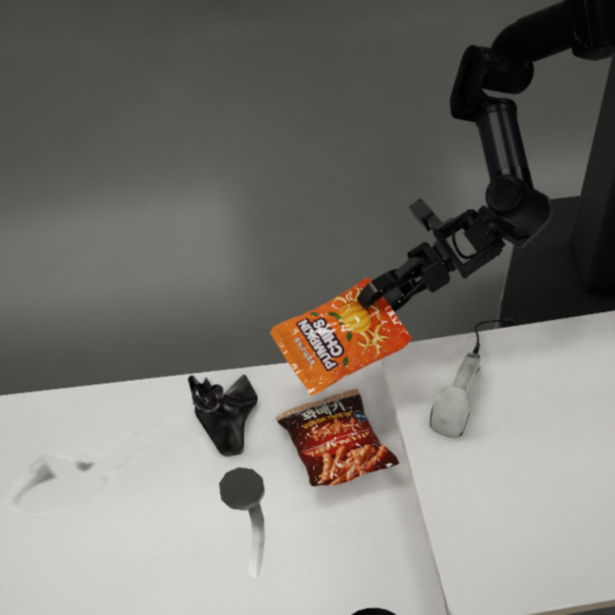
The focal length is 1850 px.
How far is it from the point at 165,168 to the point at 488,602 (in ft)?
6.346

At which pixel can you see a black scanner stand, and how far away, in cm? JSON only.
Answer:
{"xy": [218, 405], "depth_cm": 331.4}

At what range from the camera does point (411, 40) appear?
16.601 feet

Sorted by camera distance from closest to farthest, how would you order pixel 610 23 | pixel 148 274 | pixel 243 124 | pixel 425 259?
pixel 610 23 < pixel 425 259 < pixel 148 274 < pixel 243 124

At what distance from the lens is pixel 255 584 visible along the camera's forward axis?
3.249 metres

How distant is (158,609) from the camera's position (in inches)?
126.66

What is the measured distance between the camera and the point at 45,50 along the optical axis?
5.029 metres

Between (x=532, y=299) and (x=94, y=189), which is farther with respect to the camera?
(x=94, y=189)

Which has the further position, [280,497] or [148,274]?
[148,274]

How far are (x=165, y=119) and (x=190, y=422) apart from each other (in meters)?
1.601

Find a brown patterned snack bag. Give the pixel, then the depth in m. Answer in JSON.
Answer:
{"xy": [345, 443], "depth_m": 3.351}

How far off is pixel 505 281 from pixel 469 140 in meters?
0.729

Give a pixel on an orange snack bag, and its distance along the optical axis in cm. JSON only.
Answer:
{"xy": [323, 355], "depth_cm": 335.9}

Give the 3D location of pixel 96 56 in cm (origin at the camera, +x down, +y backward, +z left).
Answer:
(-68.3, -501.7, 57.3)

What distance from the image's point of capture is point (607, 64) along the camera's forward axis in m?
5.010

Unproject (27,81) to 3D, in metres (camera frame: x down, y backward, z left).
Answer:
(-0.608, -4.959, 0.752)

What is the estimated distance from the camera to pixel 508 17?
5.116m

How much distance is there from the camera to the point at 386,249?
15.156 ft

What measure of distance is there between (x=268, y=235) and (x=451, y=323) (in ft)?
1.714

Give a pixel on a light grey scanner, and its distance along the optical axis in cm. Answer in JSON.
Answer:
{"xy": [457, 408], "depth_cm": 334.9}

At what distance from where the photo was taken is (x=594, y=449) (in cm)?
337.6
